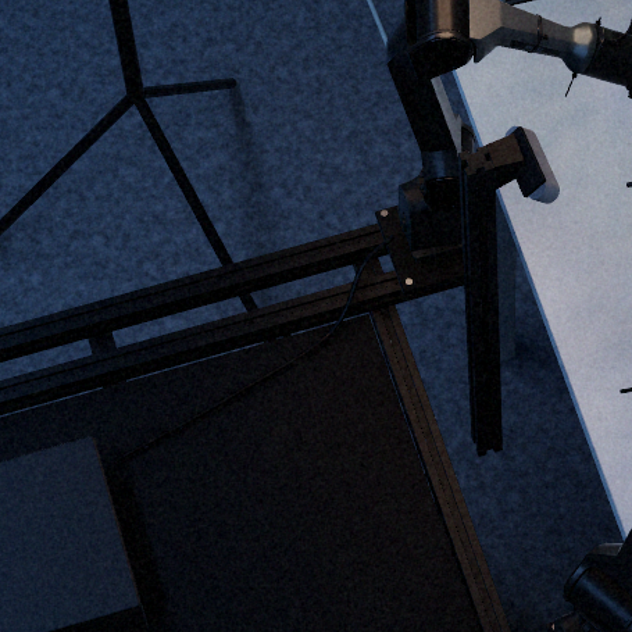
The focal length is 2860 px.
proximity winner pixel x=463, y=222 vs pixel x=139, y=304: pixel x=463, y=222
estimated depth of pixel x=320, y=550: 332 cm
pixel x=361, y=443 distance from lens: 339 cm
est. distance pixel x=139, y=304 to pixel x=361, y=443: 33 cm
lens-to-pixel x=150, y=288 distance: 349 cm
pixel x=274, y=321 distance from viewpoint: 346 cm
